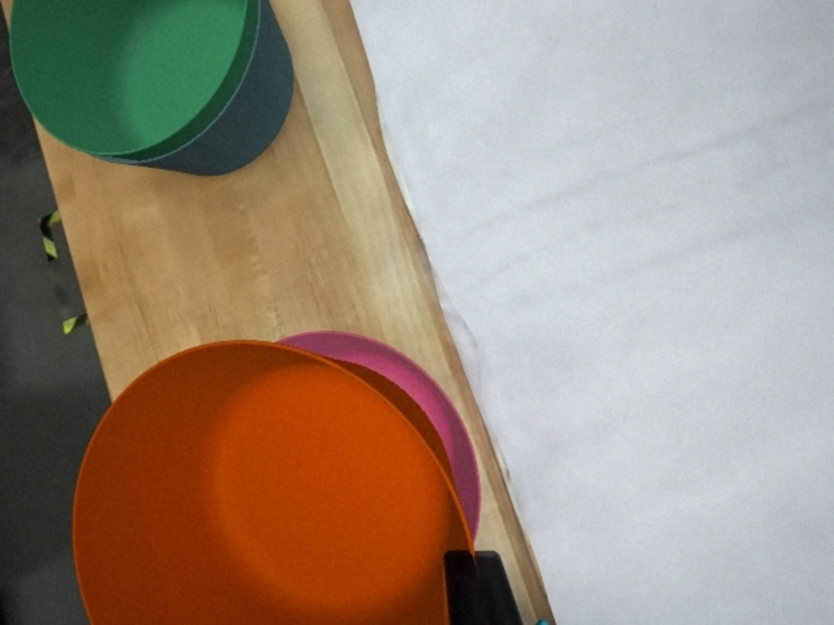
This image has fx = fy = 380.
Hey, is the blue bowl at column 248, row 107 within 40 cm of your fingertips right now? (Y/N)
Y
